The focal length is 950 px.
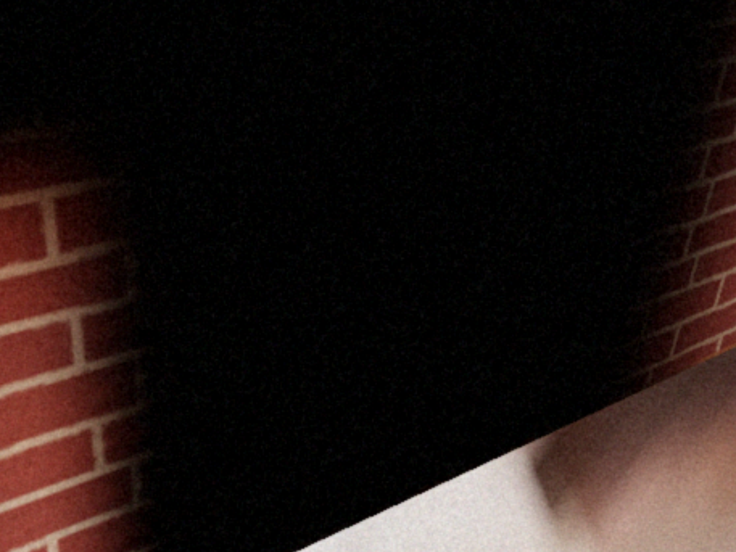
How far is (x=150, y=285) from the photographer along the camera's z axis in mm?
1307

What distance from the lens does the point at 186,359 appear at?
1404 mm

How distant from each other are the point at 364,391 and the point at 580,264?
0.530 metres

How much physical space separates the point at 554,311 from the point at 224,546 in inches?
30.86

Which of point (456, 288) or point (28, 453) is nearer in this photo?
point (28, 453)

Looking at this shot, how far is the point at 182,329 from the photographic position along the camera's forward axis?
137.4cm

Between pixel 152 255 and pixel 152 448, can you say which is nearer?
pixel 152 255

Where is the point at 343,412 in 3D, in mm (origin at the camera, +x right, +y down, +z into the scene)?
(-42, 240, 1672)

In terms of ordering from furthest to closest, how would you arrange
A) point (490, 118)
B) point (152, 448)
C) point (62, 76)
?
1. point (490, 118)
2. point (152, 448)
3. point (62, 76)

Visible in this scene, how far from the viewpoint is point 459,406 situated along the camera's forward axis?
1871mm

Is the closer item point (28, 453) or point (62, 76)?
point (62, 76)

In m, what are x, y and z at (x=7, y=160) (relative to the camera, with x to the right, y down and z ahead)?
(-0.419, -0.135, 1.108)

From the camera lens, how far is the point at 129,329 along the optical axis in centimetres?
131.9

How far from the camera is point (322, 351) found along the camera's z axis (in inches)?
61.75

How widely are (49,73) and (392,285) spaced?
0.693 metres

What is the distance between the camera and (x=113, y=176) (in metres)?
1.198

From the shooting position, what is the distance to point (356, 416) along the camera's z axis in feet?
5.567

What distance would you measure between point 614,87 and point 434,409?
68.4 centimetres

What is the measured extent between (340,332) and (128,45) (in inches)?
24.49

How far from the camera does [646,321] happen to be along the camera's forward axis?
84.67 inches

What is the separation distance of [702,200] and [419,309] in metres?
0.779

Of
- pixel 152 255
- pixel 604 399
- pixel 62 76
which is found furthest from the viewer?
pixel 604 399

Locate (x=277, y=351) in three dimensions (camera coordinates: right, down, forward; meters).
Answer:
(-0.142, 0.120, 1.507)
